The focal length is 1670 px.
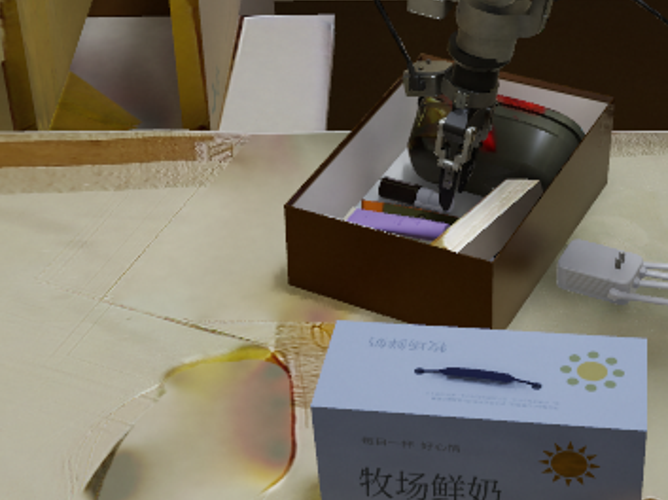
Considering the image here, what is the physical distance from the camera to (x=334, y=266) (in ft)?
5.896

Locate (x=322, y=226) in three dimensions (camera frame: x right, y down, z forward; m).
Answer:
(-0.012, -0.025, 1.769)

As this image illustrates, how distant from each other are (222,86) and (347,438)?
0.951 m

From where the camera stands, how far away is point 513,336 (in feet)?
4.799

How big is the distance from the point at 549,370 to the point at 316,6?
218.1 cm

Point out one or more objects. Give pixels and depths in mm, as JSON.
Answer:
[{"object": "milk carton box", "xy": [445, 428], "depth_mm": 1389}, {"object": "white wifi repeater", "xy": [615, 266], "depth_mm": 1805}]

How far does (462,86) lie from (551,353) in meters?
0.430

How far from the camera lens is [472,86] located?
177.3cm

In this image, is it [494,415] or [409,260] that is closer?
[494,415]

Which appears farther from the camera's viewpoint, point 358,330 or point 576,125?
point 576,125

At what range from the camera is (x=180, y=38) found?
2.069 m

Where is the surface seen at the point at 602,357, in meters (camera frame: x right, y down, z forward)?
(0.230, 0.091, 1.433)

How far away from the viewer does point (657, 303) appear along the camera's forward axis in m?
1.771

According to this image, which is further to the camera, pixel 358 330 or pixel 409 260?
pixel 409 260

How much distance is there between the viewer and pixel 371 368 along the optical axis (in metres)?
1.435

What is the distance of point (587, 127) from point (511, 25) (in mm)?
276

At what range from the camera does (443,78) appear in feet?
5.887

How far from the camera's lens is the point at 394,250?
68.49 inches
